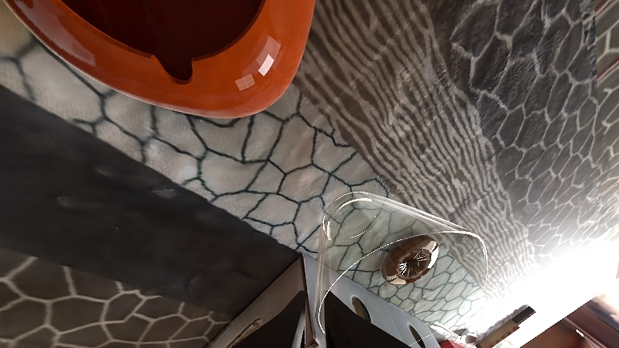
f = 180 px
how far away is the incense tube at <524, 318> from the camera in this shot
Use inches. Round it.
13 inches.
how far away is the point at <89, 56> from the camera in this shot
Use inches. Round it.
2 inches.
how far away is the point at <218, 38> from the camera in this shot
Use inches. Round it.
4 inches.
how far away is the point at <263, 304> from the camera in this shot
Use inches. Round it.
6 inches.
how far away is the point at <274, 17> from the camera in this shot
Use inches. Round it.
2 inches.
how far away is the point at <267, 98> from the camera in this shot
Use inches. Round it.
3 inches.
